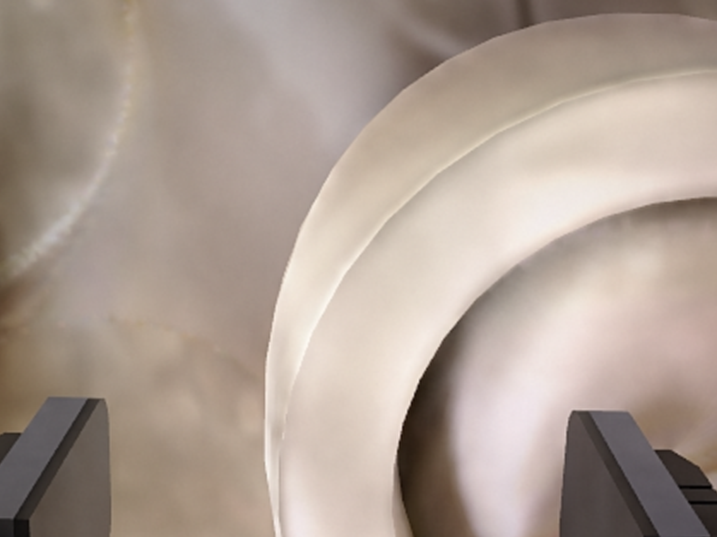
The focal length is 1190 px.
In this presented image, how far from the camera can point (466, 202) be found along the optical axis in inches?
6.53

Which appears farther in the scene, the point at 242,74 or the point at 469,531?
the point at 242,74

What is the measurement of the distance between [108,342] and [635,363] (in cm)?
16.7

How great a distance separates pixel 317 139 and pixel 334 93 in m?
0.012

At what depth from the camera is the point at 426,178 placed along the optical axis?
0.166m

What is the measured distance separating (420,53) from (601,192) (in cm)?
13.9

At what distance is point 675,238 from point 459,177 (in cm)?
4.1

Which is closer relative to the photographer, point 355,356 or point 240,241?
point 355,356

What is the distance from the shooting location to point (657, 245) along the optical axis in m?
0.186

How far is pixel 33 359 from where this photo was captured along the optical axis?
316mm

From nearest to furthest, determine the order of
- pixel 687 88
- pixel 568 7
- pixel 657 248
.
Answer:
pixel 687 88 → pixel 657 248 → pixel 568 7

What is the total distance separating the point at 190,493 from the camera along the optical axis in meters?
0.324

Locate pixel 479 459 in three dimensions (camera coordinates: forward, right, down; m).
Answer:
(0.194, 0.020, 0.031)

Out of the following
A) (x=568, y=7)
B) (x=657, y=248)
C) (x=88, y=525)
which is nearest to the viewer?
(x=88, y=525)

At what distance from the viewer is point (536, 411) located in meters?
0.192

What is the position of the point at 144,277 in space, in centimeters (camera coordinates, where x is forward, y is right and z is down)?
(31.0, -5.6, 0.2)

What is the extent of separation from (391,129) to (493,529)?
69mm

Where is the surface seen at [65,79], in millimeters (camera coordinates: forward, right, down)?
(299, -74, -48)

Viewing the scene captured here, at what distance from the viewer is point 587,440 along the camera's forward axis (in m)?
0.141

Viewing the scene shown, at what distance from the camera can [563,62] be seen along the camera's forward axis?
0.586ft

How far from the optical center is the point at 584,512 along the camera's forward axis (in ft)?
0.465

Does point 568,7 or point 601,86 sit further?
point 568,7
